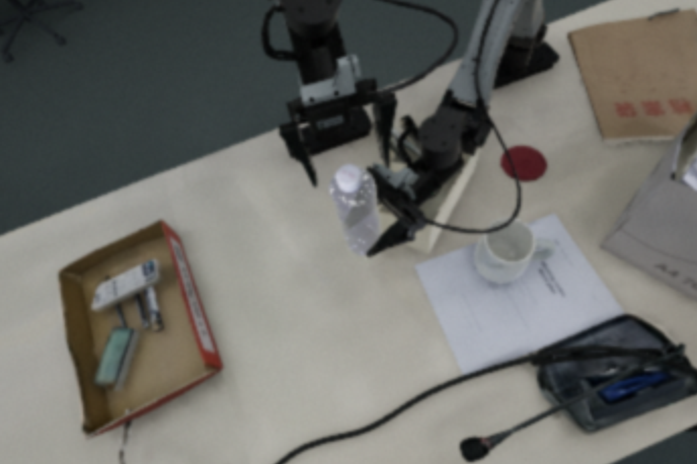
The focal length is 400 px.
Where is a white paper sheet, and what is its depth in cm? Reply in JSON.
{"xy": [529, 321], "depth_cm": 69.0}
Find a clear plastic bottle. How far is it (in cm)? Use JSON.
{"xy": [363, 221], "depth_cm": 51.6}
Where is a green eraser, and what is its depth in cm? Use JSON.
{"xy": [112, 365], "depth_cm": 72.0}
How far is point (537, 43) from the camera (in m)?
0.82
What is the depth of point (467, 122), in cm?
60.2
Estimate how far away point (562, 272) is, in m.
0.72
